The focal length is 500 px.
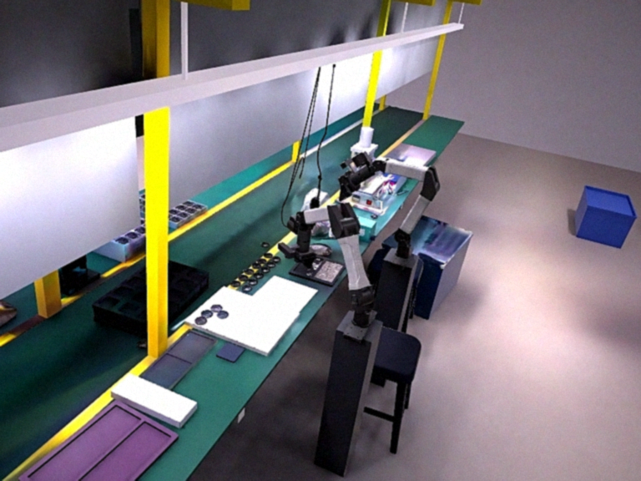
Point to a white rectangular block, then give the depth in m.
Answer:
[151,398], 1.436 m

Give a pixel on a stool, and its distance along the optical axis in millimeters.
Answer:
(398, 344), 2299 millimeters

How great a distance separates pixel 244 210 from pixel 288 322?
0.99 m

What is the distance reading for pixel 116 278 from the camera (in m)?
1.98

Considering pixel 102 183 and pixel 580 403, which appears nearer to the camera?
pixel 102 183

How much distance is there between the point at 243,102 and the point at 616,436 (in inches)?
96.75

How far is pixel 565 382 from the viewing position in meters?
2.89

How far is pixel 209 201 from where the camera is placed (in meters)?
2.70

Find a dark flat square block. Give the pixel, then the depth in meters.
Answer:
[231, 354], 1.662 meters

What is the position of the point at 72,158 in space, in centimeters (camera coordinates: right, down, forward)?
(-55.4, -18.4, 112.2)

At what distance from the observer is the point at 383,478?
2.19 meters

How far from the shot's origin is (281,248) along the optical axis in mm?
2071

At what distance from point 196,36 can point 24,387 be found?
111.8cm

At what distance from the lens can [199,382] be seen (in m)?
1.55

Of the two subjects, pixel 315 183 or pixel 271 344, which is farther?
pixel 315 183

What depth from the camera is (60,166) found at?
1.10 meters

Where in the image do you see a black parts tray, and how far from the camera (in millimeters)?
(300, 270), 2183 millimeters

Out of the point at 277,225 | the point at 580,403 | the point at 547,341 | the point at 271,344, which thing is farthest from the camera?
the point at 547,341

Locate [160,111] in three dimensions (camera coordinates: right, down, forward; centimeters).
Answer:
(-39.5, -31.8, 124.1)

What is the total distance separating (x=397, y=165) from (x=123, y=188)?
1255 mm

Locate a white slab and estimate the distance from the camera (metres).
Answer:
[270, 325], 1.806 metres

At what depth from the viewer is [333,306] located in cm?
327.4
